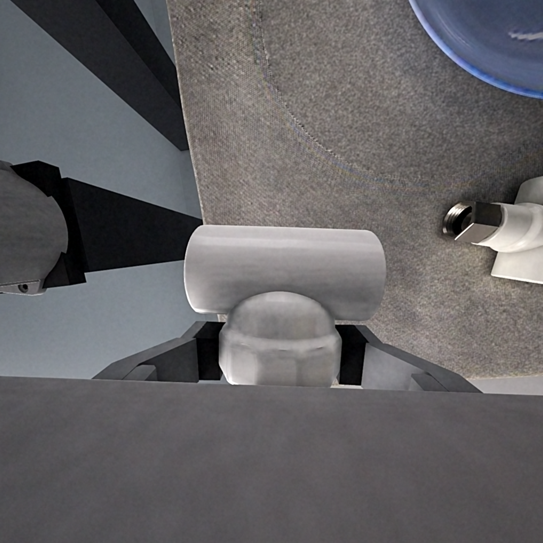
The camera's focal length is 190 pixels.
The white tee pipe at (278, 294) sits 6.0 centimeters from the camera.
From where the picture was taken, the spot at (203, 246) is about 6.2 centimeters away.
Of the spot at (368, 220) and the spot at (217, 331), the one farther from the camera is the spot at (368, 220).
The depth of the spot at (199, 102) is 13.7 centimeters.
Between the spot at (15, 86) and the spot at (415, 463), the one lying at greater depth is the spot at (15, 86).
